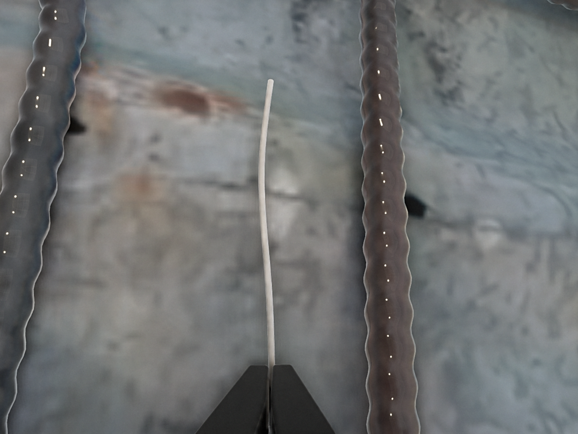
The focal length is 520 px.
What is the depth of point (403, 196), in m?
0.137
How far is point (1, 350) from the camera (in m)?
0.099
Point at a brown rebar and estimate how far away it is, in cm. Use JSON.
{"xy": [389, 311], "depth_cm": 12.1}
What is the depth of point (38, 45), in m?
0.125
